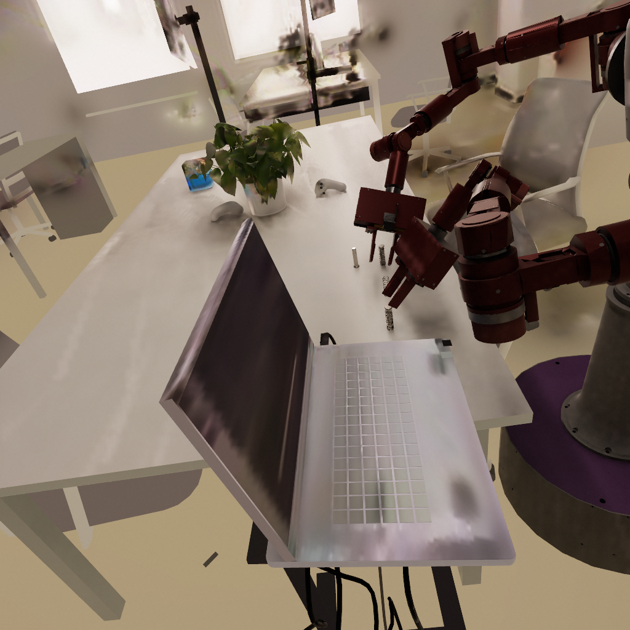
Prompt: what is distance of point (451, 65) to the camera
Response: 1237 mm

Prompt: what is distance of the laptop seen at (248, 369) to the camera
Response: 499 mm

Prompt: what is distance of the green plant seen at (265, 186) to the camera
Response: 1571 mm

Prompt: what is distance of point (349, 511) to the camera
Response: 518 mm

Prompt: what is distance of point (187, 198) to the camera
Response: 2097 mm

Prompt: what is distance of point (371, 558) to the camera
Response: 471 mm

